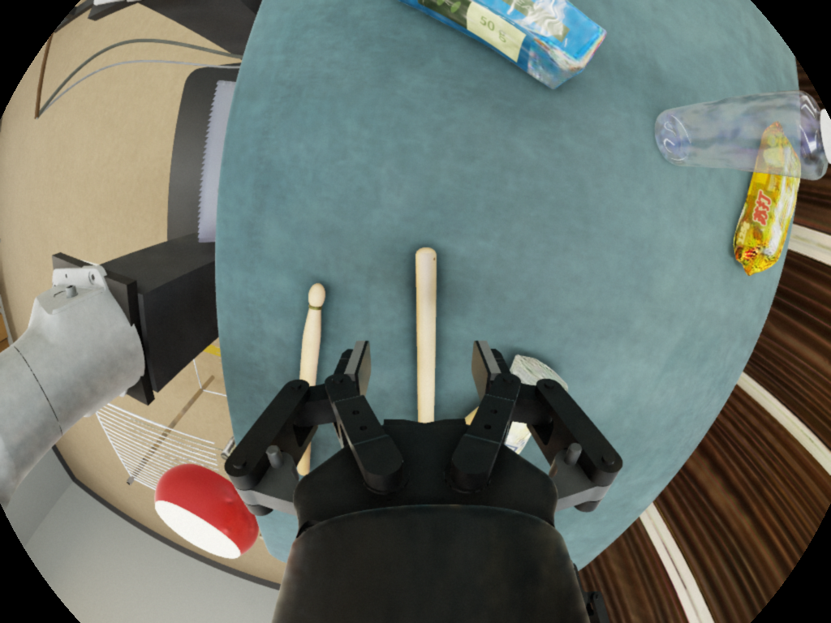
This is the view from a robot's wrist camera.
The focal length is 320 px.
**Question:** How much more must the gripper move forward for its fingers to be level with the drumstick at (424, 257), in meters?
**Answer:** Close to 0.069 m.

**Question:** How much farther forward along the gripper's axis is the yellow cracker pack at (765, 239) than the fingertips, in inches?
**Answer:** Still 1.3 in.

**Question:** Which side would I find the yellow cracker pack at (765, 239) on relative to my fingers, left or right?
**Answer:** Going by the photo, right.

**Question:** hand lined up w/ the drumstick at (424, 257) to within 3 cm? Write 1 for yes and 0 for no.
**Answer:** 0

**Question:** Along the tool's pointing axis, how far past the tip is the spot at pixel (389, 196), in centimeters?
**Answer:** Something like 8.5 cm.

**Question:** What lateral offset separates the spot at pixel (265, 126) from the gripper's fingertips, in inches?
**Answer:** Just about 4.8 in left.

